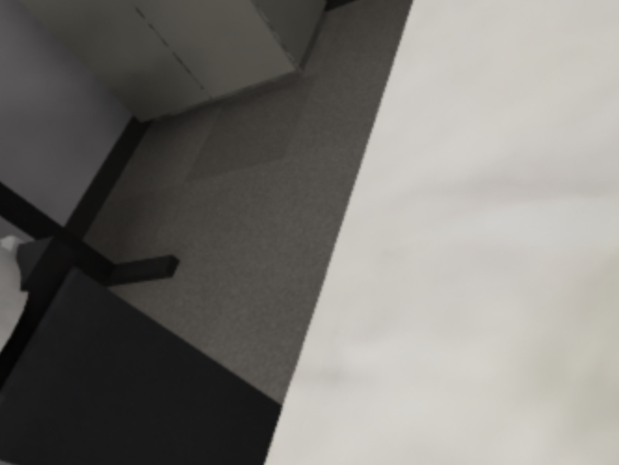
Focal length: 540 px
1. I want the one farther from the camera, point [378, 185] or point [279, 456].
Point [378, 185]
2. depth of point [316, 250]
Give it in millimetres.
1597mm
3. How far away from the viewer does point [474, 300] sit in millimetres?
271mm
